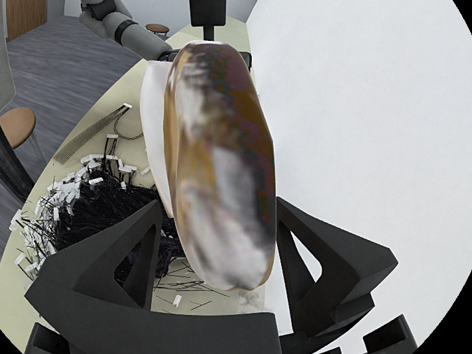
displacement to the spot at x=151, y=97, fingertip origin, gripper axes
[mm] 50 millimeters left, then 56 millimeters up, then 58 millimeters forward
side-to-side offset of the spot at x=147, y=194 from fingertips
[mm] 144 millimeters left
Which direction along each gripper axis, and how far, to get the fingertips on the spot at x=179, y=251 in mm? 58 millimeters left, then 179 millimeters down, then 90 millimeters forward
if the hand moves 130 millimeters straight ahead, does it still fall short of the spot at x=147, y=194 yes
